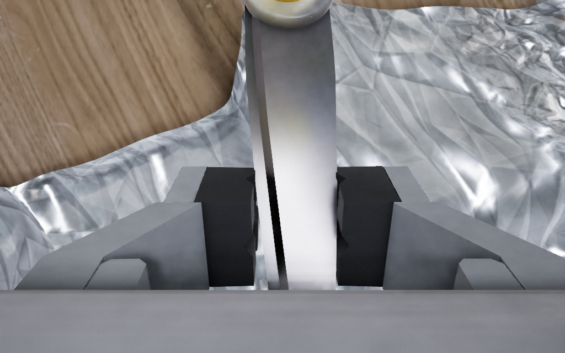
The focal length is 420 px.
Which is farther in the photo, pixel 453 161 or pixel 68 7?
pixel 68 7

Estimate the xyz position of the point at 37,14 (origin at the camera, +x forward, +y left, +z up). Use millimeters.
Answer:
(271, 157, 104)

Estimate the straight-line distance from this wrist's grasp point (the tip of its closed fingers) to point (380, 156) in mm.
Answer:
159

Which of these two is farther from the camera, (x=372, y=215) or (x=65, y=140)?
(x=65, y=140)

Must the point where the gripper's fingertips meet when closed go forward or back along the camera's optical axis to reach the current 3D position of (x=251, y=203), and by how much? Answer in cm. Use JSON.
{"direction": "back", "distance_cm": 1.9}

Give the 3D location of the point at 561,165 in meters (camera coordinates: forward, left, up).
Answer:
(0.234, -0.155, 0.006)

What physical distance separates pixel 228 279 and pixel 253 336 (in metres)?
0.05

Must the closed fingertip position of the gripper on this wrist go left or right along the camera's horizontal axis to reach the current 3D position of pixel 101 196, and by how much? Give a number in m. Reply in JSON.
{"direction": "left", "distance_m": 0.116}

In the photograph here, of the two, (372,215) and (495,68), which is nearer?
(372,215)

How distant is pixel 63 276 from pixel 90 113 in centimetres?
24.5

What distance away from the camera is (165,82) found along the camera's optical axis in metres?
0.27

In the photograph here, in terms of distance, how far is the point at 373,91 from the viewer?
0.25 metres

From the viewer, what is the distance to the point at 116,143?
0.27m

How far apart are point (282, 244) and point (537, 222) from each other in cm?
22.7

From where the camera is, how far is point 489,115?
24.3 cm

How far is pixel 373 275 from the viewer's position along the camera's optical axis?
7.6cm

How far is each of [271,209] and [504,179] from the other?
0.650 feet

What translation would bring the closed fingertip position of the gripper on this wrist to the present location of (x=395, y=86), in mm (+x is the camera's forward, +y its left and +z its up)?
(164, -65, 58)

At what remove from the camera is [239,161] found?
0.26 meters

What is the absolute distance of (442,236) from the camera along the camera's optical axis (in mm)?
61

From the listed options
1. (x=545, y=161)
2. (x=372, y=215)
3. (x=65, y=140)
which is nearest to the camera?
(x=372, y=215)

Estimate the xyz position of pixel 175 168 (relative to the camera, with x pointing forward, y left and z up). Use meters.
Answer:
(0.266, 0.068, 0.005)

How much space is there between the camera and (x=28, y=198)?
25.5 cm

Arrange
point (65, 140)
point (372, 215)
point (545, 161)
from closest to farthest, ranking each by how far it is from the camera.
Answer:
point (372, 215), point (545, 161), point (65, 140)

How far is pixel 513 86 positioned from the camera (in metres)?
0.24

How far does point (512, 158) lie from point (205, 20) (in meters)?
0.20

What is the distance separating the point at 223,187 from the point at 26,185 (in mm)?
231
